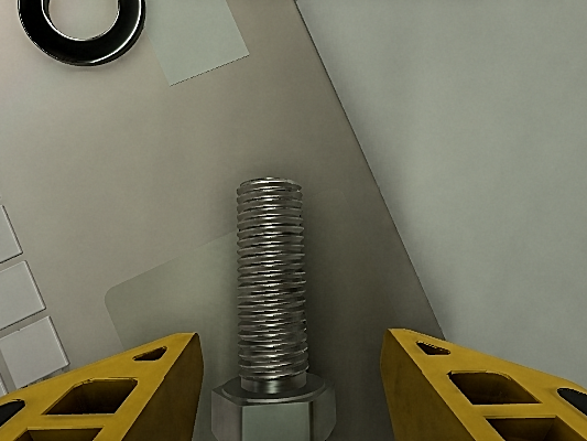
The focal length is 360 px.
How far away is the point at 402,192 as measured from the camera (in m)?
0.13

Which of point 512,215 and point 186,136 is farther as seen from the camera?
point 512,215

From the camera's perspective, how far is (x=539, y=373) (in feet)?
0.22

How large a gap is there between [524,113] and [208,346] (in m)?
0.14

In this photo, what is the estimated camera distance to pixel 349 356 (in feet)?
0.37

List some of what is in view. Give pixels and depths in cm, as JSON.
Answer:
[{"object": "large steel washer", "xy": [47, 33], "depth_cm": 10.9}, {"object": "large steel bolt", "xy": [268, 302], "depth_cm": 9.3}]

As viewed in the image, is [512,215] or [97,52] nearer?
[97,52]

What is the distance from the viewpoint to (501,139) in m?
0.14

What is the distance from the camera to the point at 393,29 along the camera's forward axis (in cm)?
13.4

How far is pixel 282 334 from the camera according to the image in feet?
0.30

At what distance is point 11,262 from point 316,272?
90mm

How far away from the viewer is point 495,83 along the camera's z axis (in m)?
0.14

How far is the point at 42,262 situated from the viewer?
10.7 centimetres

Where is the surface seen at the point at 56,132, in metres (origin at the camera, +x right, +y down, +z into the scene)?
(-0.071, -0.026, 0.110)

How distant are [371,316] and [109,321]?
80 millimetres

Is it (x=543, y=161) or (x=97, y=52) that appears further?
(x=543, y=161)

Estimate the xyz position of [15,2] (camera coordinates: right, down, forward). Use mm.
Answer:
(-85, -66, 111)

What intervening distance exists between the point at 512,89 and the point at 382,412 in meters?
0.12
